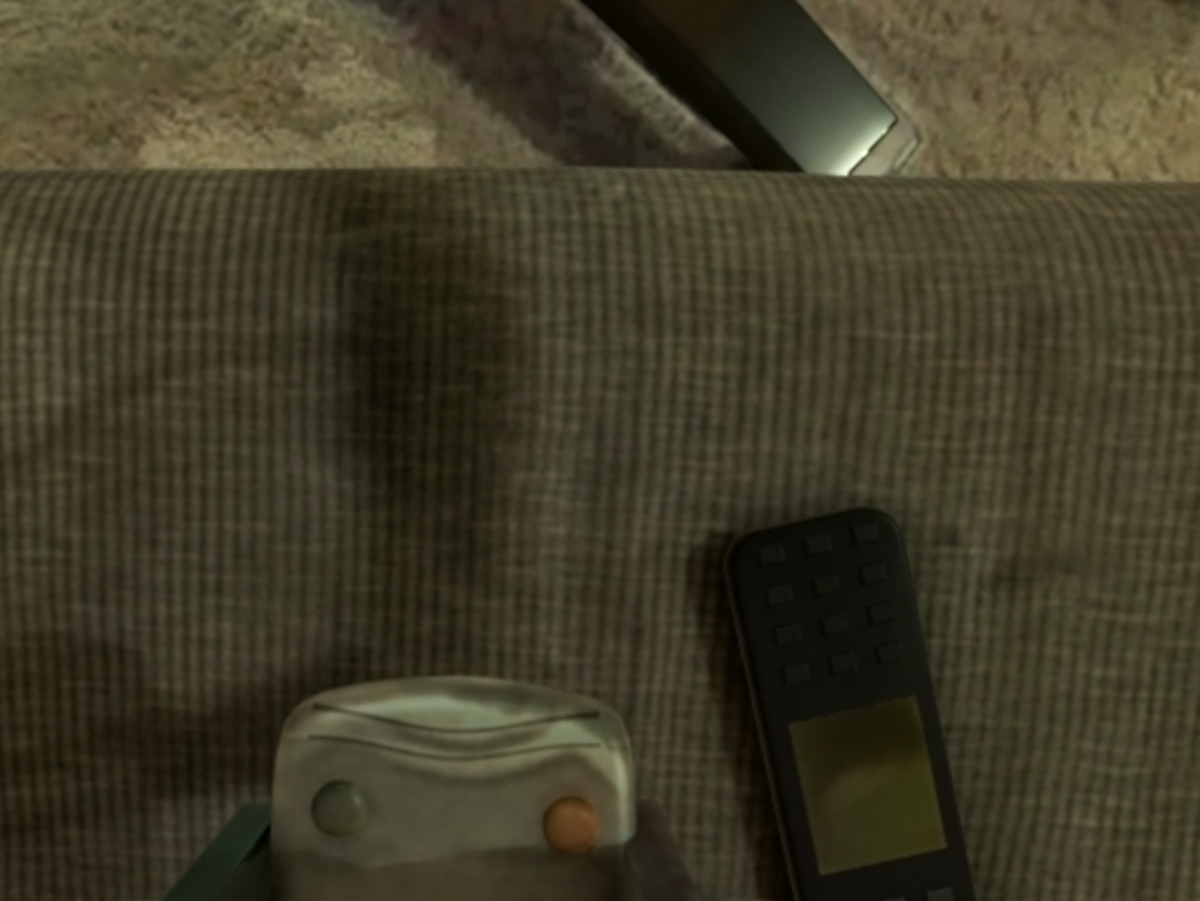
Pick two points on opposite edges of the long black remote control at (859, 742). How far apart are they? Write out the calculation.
Real span ≈ 5.3 cm
Opposite edges: (765, 763), (942, 725)
Span in pixels = √((942 - 765)² + (763 - 725)²) = 181 px
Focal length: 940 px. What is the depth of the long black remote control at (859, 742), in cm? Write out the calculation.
Distance = focal length × real span / span in pixels = 940 × 5.3 / 181 = 27.5 cm
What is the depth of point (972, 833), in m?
0.30
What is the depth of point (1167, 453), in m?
0.29
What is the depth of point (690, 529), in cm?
29.1
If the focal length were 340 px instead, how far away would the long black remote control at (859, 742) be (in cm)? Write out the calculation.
Distance = focal length × real span / span in pixels = 340 × 5.3 / 181 = 10.0 cm
